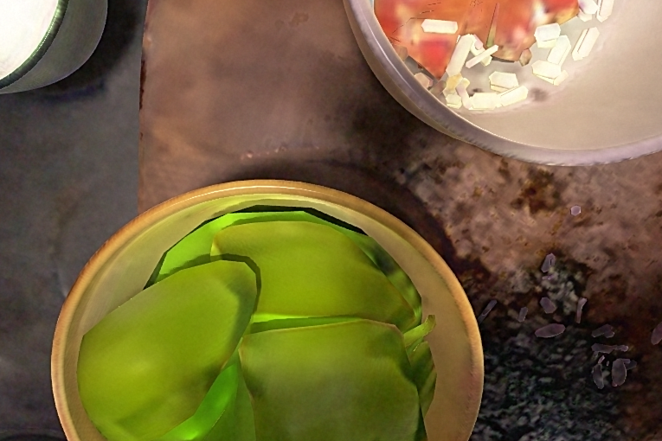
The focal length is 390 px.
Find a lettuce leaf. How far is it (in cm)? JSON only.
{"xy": [337, 439], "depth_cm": 11.0}
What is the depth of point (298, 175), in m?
0.144
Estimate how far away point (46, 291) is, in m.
0.241
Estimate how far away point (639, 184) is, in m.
0.145
